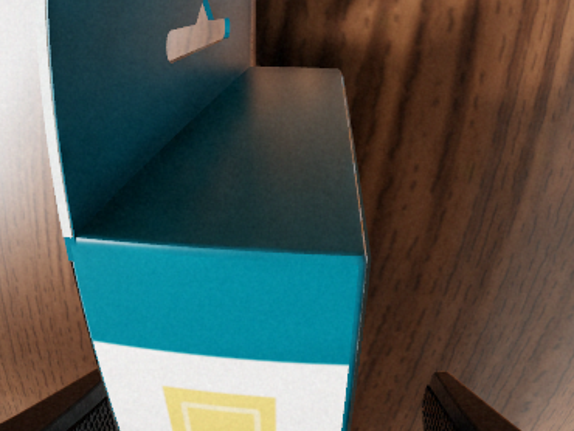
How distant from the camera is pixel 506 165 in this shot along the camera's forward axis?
0.11 m

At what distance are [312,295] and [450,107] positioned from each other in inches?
3.34

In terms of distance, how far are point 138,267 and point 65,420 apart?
51mm

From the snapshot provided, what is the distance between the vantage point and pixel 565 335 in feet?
0.42

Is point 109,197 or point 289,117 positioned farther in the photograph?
point 289,117

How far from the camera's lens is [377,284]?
0.12 m

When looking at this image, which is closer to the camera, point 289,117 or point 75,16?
point 75,16

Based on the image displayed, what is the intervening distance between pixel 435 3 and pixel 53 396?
0.343 feet

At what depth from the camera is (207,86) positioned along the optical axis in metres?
0.06

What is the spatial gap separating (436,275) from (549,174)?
39 millimetres

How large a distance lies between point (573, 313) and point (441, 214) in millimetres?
57

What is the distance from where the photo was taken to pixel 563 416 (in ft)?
0.47

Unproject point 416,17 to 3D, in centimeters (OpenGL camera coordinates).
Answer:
(2.7, 4.2, -9.5)

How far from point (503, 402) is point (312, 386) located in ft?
0.45

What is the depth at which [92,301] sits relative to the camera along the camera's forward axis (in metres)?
0.03

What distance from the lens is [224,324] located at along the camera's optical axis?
0.106 ft

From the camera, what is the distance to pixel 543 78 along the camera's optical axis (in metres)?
0.10

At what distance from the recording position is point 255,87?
0.254ft

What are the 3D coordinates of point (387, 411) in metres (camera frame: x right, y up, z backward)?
(0.031, -0.063, -0.144)

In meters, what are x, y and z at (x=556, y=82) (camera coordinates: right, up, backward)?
(0.062, 0.030, -0.097)
